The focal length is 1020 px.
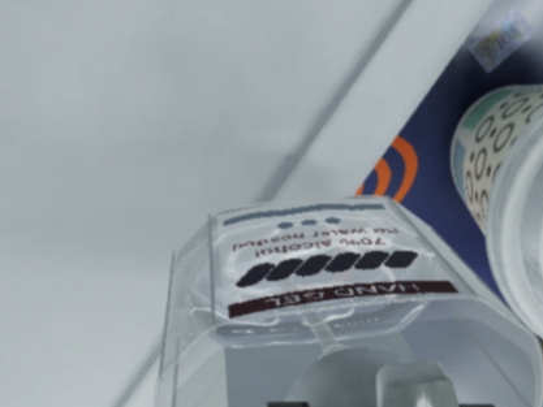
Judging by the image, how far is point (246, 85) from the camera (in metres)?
0.335

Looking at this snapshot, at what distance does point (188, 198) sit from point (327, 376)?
0.174 meters

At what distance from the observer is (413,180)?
420 millimetres

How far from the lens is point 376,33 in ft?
1.097

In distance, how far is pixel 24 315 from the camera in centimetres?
34.6

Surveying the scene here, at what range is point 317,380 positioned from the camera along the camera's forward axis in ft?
0.577

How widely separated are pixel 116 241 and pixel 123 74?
5.6 cm

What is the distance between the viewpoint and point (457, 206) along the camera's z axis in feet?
1.393

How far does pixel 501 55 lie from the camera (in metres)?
0.412

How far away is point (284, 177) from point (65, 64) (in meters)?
0.080

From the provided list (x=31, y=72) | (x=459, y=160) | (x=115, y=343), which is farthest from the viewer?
(x=459, y=160)

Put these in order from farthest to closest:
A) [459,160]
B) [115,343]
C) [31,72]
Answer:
[459,160], [115,343], [31,72]

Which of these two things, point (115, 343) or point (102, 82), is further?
point (115, 343)

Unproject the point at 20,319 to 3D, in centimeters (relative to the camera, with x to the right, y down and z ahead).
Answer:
(-8.6, 4.0, 34.6)

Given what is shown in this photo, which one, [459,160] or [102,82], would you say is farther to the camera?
[459,160]

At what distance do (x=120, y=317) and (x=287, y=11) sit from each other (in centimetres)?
11.8

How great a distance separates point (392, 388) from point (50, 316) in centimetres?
25.0

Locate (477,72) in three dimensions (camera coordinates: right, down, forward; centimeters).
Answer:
(8.2, -5.3, 41.3)

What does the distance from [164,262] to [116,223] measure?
21 millimetres

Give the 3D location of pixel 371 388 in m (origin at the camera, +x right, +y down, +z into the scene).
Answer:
(0.016, 0.030, 0.165)

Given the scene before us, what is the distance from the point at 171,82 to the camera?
0.332 metres

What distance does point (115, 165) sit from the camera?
337mm
